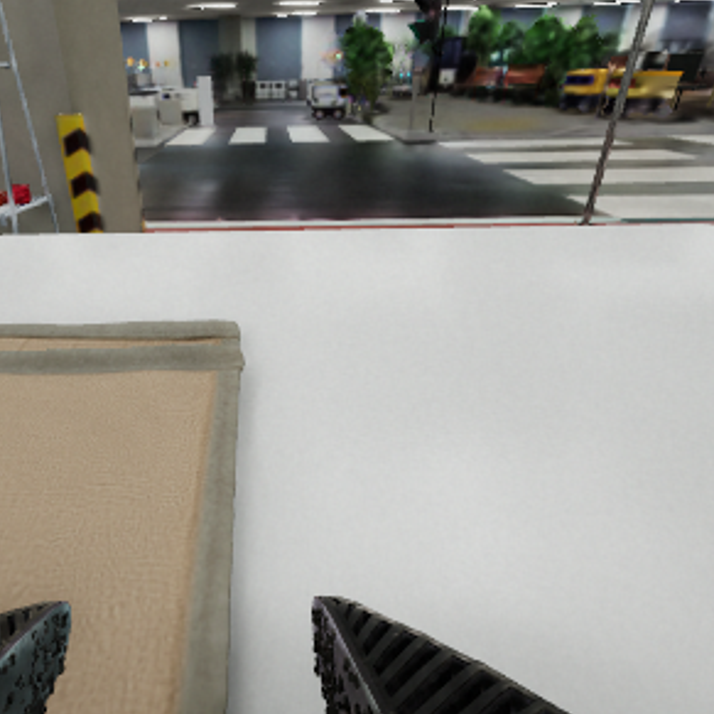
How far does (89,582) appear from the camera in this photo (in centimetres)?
13.2

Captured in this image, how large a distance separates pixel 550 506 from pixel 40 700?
0.543 ft

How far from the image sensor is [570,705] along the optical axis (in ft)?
0.484

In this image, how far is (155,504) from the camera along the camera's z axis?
15.2 cm

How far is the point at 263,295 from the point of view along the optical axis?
0.959ft

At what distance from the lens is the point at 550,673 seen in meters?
0.152

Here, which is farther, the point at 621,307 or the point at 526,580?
the point at 621,307

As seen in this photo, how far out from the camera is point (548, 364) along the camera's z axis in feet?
0.872

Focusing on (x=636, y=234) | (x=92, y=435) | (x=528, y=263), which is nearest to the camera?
(x=92, y=435)

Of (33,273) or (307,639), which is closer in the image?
(307,639)

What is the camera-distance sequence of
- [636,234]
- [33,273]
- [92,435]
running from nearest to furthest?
[92,435]
[33,273]
[636,234]

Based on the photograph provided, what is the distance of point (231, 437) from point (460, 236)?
30.9 centimetres

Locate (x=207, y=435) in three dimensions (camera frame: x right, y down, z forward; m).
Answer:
(-0.063, 0.029, 0.179)

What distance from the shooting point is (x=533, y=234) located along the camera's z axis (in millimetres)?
432

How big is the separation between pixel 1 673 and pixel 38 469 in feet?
0.366

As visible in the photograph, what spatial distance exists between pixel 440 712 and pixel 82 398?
0.590 ft

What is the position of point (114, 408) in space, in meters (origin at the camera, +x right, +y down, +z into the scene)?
(-0.110, 0.022, 0.183)

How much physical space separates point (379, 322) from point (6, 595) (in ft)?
0.702

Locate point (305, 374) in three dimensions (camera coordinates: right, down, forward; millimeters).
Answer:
(-31, 5, 232)

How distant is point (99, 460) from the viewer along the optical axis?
0.518 ft

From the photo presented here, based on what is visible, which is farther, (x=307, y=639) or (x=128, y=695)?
(x=307, y=639)

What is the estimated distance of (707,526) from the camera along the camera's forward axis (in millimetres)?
199
